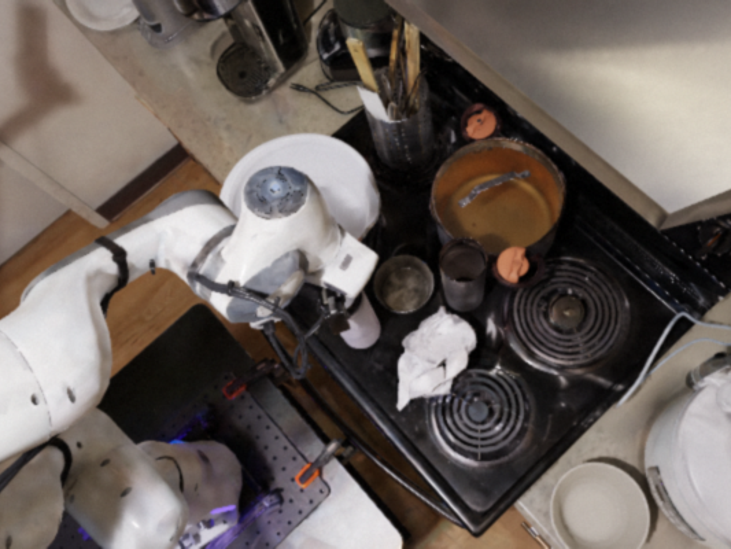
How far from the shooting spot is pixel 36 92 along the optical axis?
189.1 cm

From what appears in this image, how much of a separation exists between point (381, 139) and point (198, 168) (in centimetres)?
142.5

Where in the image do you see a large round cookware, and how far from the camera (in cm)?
[495, 205], 111.1 cm

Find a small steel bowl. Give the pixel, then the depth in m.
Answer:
(414,283), 1.250 m

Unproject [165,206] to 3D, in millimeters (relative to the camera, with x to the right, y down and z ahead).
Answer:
(-224, -76, 754)

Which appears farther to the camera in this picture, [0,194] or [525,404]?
[0,194]

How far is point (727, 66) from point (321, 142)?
0.903 m

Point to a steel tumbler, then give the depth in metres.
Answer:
[468, 275], 1.215 metres

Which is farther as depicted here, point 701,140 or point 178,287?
point 178,287

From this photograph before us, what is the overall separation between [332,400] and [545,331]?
1081 mm

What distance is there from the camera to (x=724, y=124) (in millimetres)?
378

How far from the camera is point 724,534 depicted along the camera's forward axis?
865mm

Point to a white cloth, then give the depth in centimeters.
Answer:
(454,338), 111.4 centimeters

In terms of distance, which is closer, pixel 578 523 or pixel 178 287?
pixel 578 523

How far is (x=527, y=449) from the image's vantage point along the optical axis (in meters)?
1.122

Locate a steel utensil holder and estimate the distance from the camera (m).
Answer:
(416,154), 1.266 m

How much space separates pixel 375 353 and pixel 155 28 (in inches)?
36.13

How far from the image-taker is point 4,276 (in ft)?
8.081

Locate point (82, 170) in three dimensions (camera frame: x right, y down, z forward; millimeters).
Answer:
(-924, -339, 2211)

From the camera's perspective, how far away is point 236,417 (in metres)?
1.238

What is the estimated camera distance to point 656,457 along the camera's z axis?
3.350 feet

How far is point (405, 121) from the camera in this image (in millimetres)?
1150
